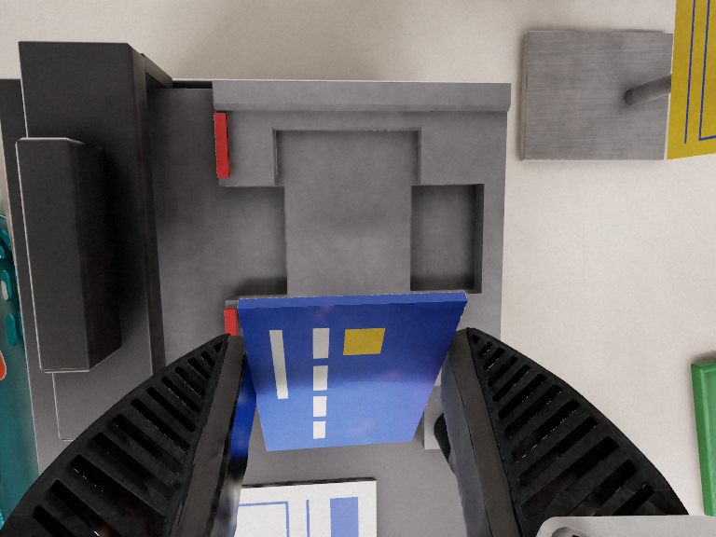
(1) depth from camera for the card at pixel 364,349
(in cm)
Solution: 12.2 cm
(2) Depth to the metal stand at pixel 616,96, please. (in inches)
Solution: 13.3 in
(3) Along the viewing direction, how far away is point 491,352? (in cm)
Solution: 12.3 cm
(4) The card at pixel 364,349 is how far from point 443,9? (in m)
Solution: 0.295 m
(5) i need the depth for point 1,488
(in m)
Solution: 0.284 m
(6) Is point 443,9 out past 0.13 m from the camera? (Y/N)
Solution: Y
